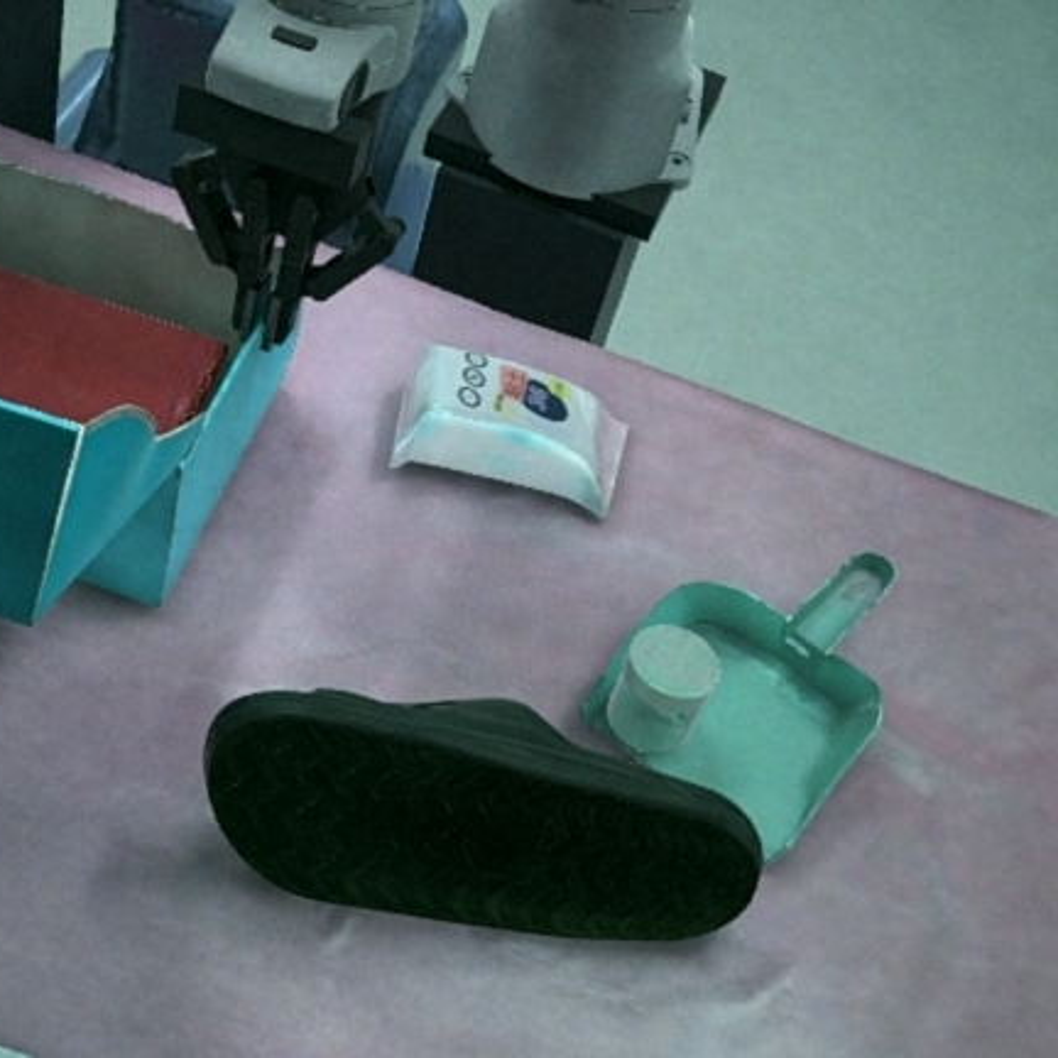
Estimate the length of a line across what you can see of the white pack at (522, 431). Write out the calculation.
Physical size ≈ 13.9 cm
Edge pixels: (401, 402), (622, 455)
Apparent size = √((622 − 401)² + (455 − 402)²) = 227 px
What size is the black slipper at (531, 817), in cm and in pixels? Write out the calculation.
Physical size ≈ 26.8 cm
Edge pixels: (203, 771), (763, 851)
Apparent size = √((763 − 203)² + (851 − 771)²) = 566 px
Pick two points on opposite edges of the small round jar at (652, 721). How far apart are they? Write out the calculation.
Physical size ≈ 4.5 cm
Edge pixels: (610, 701), (687, 738)
Apparent size = √((687 − 610)² + (738 − 701)²) = 85 px
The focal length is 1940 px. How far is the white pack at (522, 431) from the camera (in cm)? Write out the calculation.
Depth = focal length × physical size ÷ apparent size = 1940 × 13.9 ÷ 227 = 118.8 cm
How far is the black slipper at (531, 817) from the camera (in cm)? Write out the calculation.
Depth = focal length × physical size ÷ apparent size = 1940 × 26.8 ÷ 566 = 91.9 cm
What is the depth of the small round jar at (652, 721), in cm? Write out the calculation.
Depth = focal length × physical size ÷ apparent size = 1940 × 4.5 ÷ 85 = 102.7 cm
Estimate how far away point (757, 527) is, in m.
1.16
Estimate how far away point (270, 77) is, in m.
0.89
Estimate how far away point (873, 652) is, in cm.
111.1
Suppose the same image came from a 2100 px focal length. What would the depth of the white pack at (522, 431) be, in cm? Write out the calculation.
Depth = focal length × physical size ÷ apparent size = 2100 × 13.9 ÷ 227 = 128.6 cm
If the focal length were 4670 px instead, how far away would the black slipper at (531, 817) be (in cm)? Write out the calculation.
Depth = focal length × physical size ÷ apparent size = 4670 × 26.8 ÷ 566 = 221.1 cm
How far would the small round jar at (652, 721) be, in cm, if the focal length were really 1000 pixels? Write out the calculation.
Depth = focal length × physical size ÷ apparent size = 1000 × 4.5 ÷ 85 = 52.9 cm
